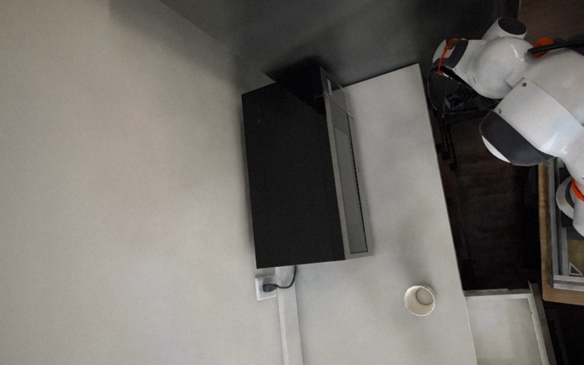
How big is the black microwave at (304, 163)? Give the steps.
Real span ≈ 60.2 cm
Edges: (296, 74), (315, 263)
Span in the image = √((315 - 296)² + (263 - 74)²) = 190 px
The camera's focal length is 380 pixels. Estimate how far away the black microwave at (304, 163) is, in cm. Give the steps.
Distance from the camera = focal length × real span / span in the image = 380 × 60.2 / 190 = 120.4 cm
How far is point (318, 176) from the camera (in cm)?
114.0
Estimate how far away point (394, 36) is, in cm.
117.0
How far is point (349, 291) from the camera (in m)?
1.35
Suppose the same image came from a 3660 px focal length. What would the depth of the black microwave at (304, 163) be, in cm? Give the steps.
Distance from the camera = focal length × real span / span in the image = 3660 × 60.2 / 190 = 1159.6 cm
